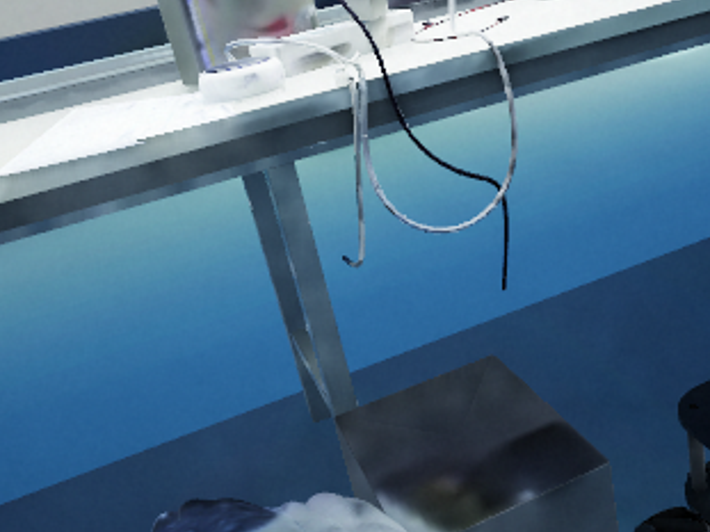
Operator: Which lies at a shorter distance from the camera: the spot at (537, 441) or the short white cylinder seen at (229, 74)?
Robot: The closer one is the short white cylinder seen at (229, 74).
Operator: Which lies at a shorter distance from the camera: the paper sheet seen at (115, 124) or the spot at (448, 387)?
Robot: The closer one is the paper sheet seen at (115, 124).
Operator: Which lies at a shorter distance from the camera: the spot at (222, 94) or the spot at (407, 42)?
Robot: The closer one is the spot at (222, 94).
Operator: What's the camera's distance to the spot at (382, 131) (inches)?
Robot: About 42.8 inches.
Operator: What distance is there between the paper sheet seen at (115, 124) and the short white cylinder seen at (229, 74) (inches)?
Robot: I'd say 4.9 inches.
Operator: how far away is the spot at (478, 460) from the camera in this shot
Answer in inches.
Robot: The spot at (478, 460) sits about 38.6 inches away.
